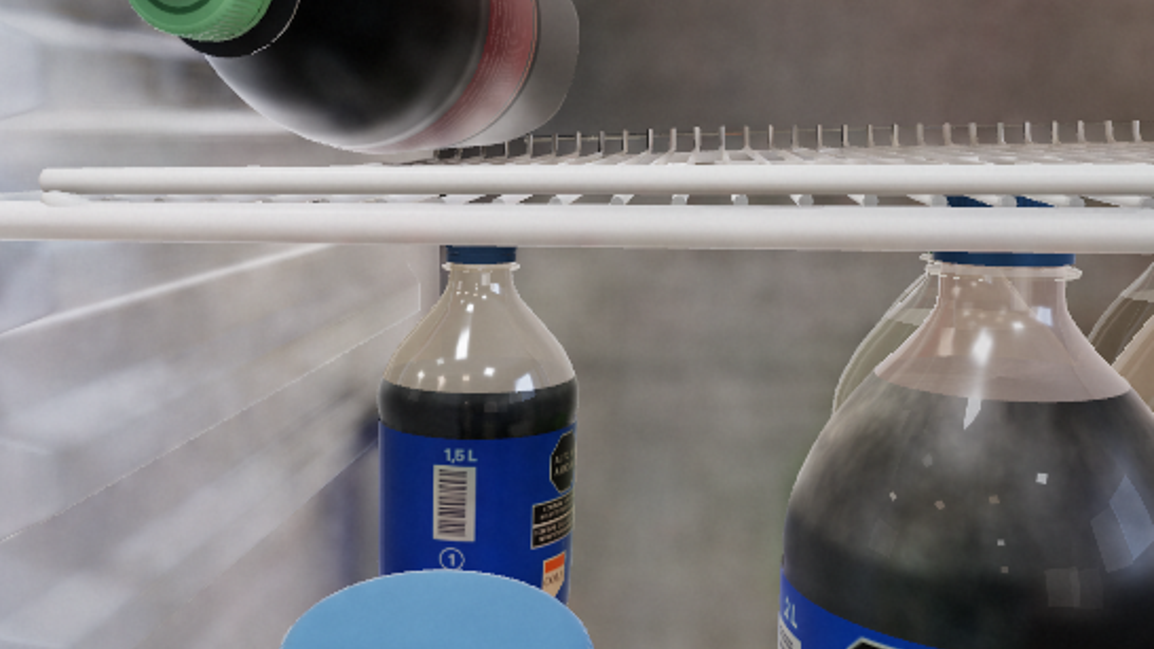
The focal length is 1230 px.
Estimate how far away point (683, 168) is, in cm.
20.1
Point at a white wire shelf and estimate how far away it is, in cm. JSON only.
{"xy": [121, 208], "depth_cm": 22.0}
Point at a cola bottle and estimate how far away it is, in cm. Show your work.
Position in the image: (444, 440)
Endpoints: (378, 428), (576, 435)
Span in pixels = √((576 - 378)² + (435 - 428)²) = 198 px
Real span ≈ 8.2 cm
Depth = focal length · real span / span in pixels = 1230 · 8.2 / 198 = 50.9 cm
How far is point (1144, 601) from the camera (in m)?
0.24
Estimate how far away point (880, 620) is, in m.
0.25
